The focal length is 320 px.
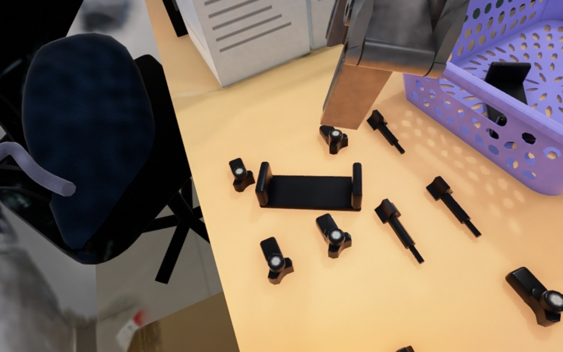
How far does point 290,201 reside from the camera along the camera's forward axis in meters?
0.242

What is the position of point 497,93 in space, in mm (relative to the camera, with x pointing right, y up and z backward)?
(132, 50, -197)

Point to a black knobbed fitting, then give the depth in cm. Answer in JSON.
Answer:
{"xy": [539, 297], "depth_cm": 17.3}

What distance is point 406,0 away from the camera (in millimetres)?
109

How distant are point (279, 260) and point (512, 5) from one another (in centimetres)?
32.7

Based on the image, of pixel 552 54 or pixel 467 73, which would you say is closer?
pixel 467 73

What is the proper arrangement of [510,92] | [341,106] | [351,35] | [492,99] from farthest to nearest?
1. [510,92]
2. [492,99]
3. [341,106]
4. [351,35]

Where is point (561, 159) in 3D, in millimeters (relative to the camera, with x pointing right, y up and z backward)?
(163, 10, -187)

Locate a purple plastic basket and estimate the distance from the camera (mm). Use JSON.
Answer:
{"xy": [457, 125], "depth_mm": 254}

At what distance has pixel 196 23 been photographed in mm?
321

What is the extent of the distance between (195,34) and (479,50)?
0.300m

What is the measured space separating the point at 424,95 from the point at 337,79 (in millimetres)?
161

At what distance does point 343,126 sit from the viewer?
174 millimetres

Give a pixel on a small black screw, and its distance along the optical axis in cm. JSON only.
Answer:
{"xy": [382, 210], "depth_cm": 22.3}

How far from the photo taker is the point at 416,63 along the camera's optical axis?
101mm

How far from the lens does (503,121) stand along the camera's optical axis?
0.769 ft

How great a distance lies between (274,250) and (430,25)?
6.17 inches

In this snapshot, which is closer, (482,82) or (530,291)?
(530,291)

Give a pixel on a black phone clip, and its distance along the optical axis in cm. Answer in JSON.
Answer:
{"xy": [330, 197], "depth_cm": 23.9}

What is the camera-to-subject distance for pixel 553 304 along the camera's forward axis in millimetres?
165

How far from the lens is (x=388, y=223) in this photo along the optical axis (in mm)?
220
